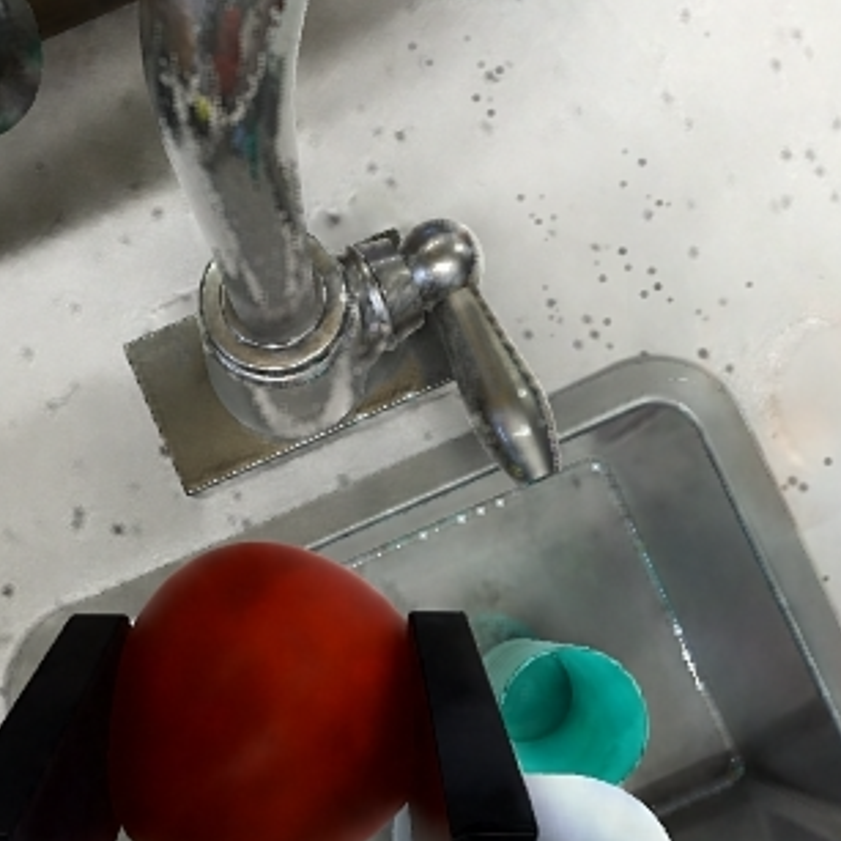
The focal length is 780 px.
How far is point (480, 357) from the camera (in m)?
0.201
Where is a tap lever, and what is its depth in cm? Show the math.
Location: (447, 286)
Opposite edges: (412, 230), (524, 487)
Span in the image = √((524 - 412)² + (487 - 230)²) = 280 px
True span ≈ 7.3 cm
Distance = focal length · true span / span in the image = 780 · 7.3 / 280 = 20.3 cm
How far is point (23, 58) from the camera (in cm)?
18.4
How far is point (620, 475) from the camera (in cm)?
30.9
